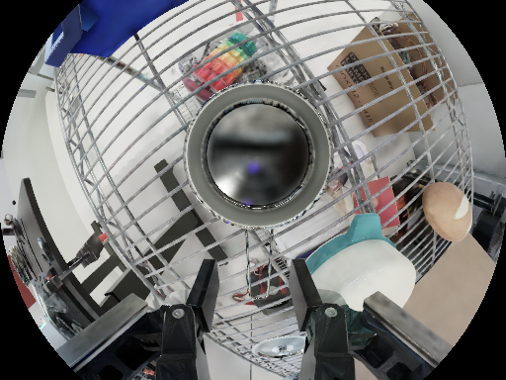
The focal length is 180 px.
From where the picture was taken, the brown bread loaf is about 11 cm away.
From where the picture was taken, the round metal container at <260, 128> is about 13 cm away.
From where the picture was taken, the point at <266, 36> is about 13 cm away.
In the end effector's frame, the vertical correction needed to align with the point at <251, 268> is 4 cm down.
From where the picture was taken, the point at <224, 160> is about 13 cm away.
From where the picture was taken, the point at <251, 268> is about 16 cm away.
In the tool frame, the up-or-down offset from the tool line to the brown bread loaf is 4 cm up.
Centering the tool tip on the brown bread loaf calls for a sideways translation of 19 cm right.
